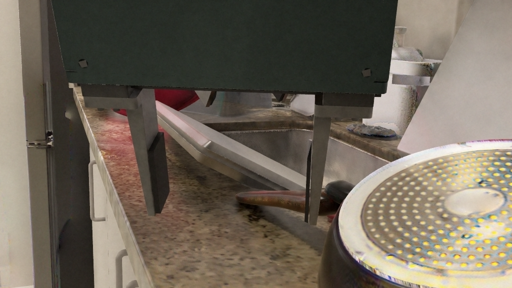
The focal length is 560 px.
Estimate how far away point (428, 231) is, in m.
0.359
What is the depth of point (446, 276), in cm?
31.3
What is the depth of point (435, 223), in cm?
36.6
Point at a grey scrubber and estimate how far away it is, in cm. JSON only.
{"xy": [374, 133], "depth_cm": 97.4}
